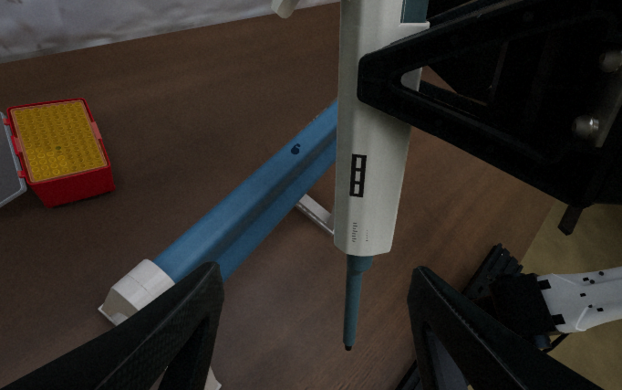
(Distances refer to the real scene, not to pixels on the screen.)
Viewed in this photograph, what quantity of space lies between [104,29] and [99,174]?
0.328 m

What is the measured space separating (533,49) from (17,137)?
53.0cm

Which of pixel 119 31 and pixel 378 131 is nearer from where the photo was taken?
pixel 378 131

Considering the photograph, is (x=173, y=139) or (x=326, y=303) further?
(x=173, y=139)

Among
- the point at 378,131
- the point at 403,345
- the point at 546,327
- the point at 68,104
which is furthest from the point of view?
the point at 403,345

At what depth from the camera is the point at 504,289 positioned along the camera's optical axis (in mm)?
421

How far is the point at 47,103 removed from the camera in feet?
1.409

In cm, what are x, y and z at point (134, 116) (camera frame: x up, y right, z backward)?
(12.8, -28.7, -53.1)

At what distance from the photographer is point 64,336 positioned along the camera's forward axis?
36.7cm

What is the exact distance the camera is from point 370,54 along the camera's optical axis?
0.352 ft

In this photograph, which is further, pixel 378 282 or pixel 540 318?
pixel 378 282

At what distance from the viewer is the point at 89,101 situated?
51.6 centimetres

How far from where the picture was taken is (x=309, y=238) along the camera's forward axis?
0.530 m

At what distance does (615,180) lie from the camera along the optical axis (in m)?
0.096

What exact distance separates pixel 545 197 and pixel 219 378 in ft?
2.726

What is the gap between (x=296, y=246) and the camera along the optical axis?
51.6 cm

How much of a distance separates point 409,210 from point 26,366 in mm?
581

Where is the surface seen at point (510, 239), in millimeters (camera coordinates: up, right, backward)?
(-94, 419, -689)

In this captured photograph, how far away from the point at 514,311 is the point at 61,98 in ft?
2.316

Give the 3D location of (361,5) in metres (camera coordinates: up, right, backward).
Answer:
(0.061, 0.016, -0.103)

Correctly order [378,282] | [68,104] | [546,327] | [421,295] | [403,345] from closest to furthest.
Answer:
[421,295] < [546,327] < [68,104] < [403,345] < [378,282]

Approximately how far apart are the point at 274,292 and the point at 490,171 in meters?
0.608

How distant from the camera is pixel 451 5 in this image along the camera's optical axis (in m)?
1.050
